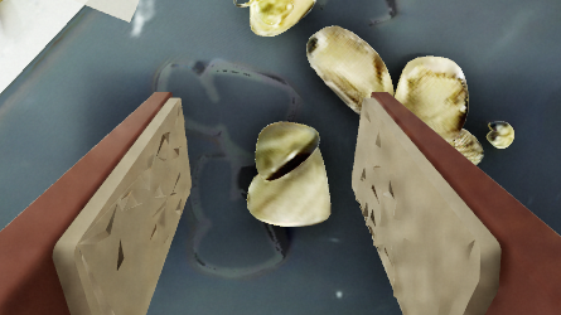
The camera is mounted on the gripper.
The forward distance from the fingertips along the approach axis to the gold earring near (299, 194) is 12 mm.
The forward distance from the fingertips along the approach axis to the gold heart pendant is 34 mm.
The forward distance from the fingertips along the approach axis to point (458, 111) is 17 mm.
The forward distance from the fingertips along the approach axis to point (187, 245) is 9 mm.
To bring the tool in line with point (187, 245), nudge it left.
